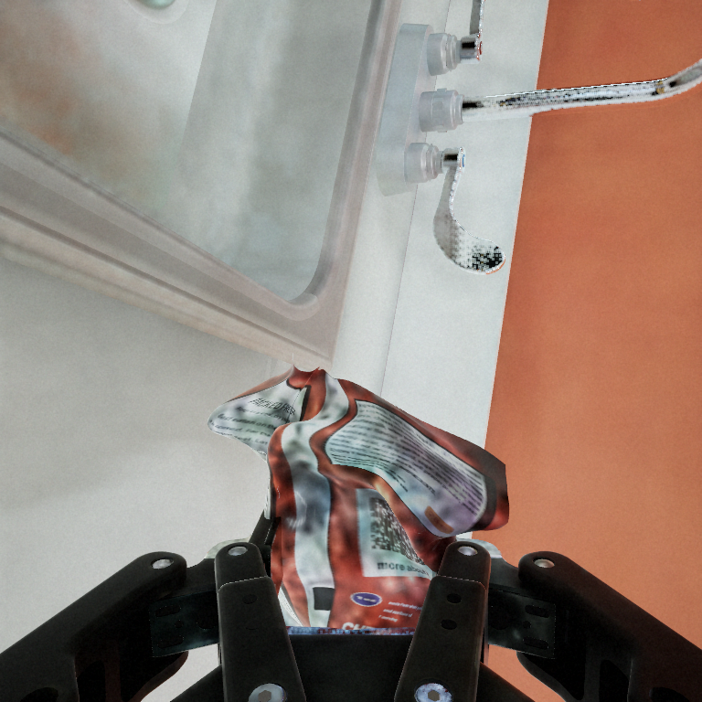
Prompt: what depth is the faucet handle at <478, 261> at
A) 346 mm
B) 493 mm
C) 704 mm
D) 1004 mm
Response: A

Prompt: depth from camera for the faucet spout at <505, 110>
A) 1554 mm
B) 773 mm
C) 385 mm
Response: C

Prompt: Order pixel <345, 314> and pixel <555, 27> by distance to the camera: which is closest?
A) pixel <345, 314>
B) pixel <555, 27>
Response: A

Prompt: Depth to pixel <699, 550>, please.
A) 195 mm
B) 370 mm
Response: B

